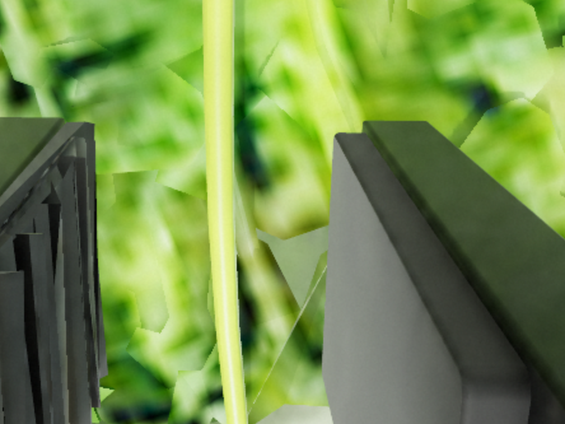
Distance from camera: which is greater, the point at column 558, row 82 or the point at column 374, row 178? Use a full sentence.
In this photo, of the point at column 558, row 82 and the point at column 374, row 178, the more distant one is the point at column 558, row 82.
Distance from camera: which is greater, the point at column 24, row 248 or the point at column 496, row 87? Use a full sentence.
In this photo, of the point at column 24, row 248 and the point at column 496, row 87, the more distant one is the point at column 496, row 87.
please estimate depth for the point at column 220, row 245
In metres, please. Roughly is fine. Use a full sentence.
The point at column 220, row 245 has a depth from the camera of 0.10 m.
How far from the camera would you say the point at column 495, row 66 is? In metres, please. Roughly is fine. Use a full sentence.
Along the camera's viewing axis, the point at column 495, row 66 is 0.10 m out.
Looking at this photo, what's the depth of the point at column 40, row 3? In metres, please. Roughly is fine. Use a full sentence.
The point at column 40, row 3 is at a depth of 0.10 m.
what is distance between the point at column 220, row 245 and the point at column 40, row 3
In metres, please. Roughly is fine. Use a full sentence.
The real-world distance between the point at column 220, row 245 and the point at column 40, row 3 is approximately 0.04 m.
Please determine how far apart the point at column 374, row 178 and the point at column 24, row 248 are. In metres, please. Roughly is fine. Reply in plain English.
Straight-line distance, the point at column 374, row 178 to the point at column 24, row 248: 0.03 m.
